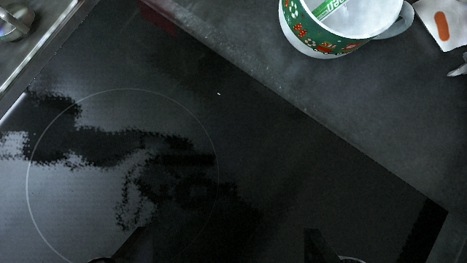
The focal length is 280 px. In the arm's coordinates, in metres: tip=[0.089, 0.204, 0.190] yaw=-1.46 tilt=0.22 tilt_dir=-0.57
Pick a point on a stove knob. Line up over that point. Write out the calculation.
Stove knob: pixel (22, 21)
Going straight down, the gripper lands at: (211, 199)
Error right in the image ~ -0.211 m
Error up in the image ~ 0.200 m
Image right, in the arm's axes = (cos(yaw), sin(yaw)) = (cos(-1.46), sin(-1.46)) = (0.111, -0.994)
Image up, in the arm's axes = (-sin(yaw), cos(yaw)) = (0.994, 0.111)
Move = error right * image right + error up * image up = -0.211 * (0.111, -0.994) + 0.200 * (0.994, 0.111) = (0.175, 0.232) m
New position = tip + move = (0.089, 0.204) + (0.175, 0.232) = (0.264, 0.436) m
Distance to move = sqrt(0.175**2 + 0.232**2) = 0.291 m
Lined up already (within 0.02 m)? 0.291 >= 0.02, so no
